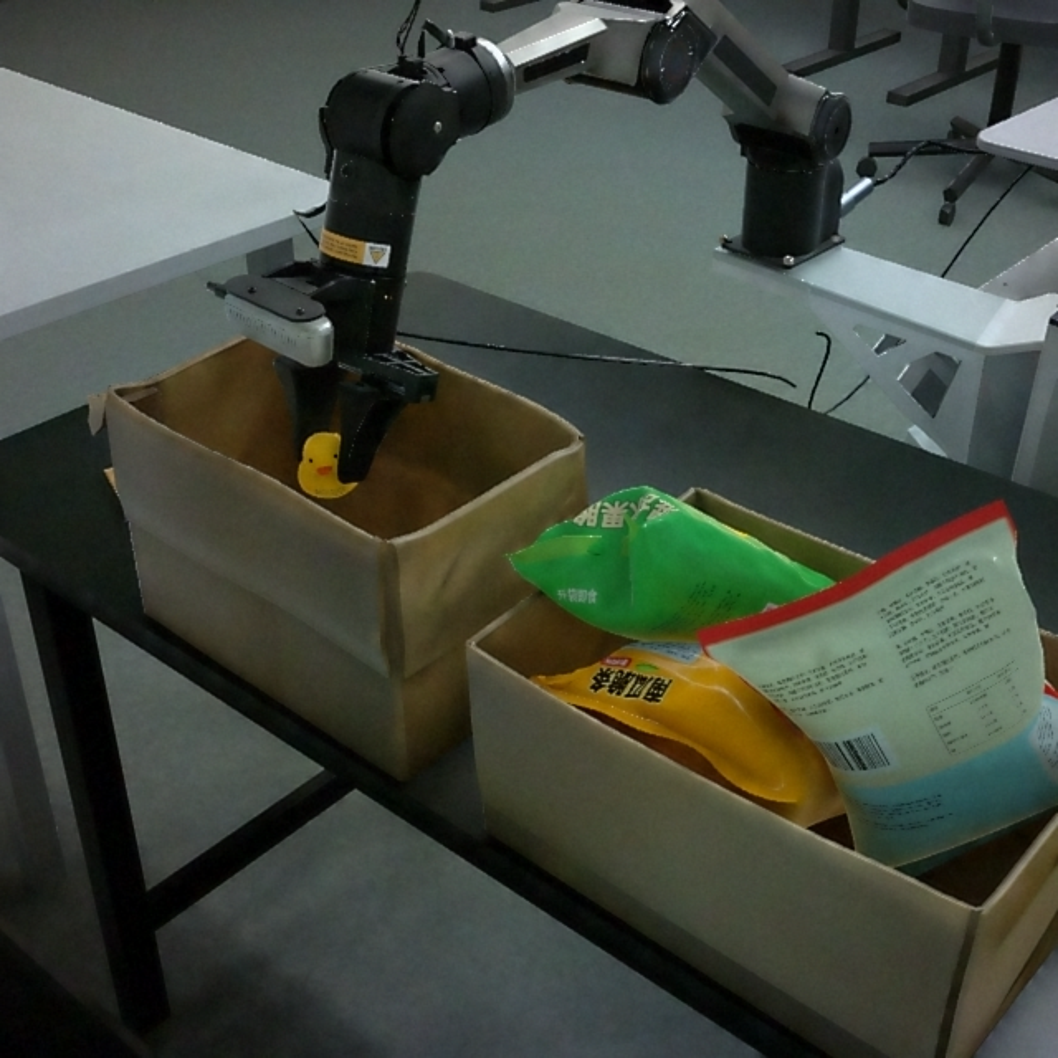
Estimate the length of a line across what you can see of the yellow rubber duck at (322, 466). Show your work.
Physical size ≈ 4.4 cm
Endpoints: (311, 436), (333, 497)
Size in the image = √((333 − 311)² + (497 − 436)²) = 65 px
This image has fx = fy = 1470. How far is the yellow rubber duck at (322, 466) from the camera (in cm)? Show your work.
Depth = focal length × physical size / size in the image = 1470 × 4.4 / 65 = 99.5 cm
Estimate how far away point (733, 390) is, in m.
1.354
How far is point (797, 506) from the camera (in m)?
1.184
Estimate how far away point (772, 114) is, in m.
1.249
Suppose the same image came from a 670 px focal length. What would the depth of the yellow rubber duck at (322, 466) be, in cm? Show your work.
Depth = focal length × physical size / size in the image = 670 × 4.4 / 65 = 45.4 cm
